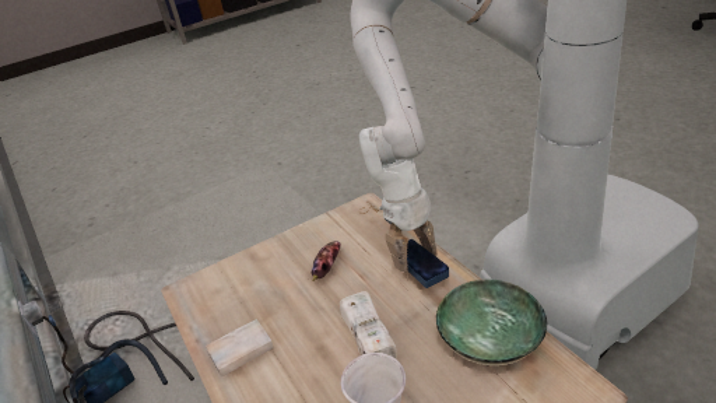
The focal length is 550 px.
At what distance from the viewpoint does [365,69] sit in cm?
116.0

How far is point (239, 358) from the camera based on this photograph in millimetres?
1071

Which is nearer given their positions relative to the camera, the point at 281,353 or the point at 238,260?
the point at 281,353

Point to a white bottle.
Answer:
(360, 314)

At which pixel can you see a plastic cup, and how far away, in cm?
(379,370), 92.0 cm

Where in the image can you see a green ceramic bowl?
[485,314]

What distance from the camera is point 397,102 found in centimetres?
108.2

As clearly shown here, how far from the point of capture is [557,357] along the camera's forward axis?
3.308ft

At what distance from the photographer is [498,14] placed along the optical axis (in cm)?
115.3

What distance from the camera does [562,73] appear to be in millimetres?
1061

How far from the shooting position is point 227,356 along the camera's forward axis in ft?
3.54

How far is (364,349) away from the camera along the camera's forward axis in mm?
1007

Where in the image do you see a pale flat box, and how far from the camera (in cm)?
(245, 336), 111.3 cm

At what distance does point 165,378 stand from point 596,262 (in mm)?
1244

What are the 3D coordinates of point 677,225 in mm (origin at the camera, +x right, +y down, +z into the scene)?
(834, 64, 1437)

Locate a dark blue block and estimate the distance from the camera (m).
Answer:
[427,272], 1.144 m

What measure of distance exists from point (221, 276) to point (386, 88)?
1.937ft

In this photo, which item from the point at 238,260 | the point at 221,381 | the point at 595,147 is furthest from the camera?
the point at 238,260

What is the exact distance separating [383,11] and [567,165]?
20.16 inches

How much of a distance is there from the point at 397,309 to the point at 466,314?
0.14 meters

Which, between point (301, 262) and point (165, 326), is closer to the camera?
point (301, 262)

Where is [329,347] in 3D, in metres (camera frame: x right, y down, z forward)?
(-0.057, 0.290, 1.093)
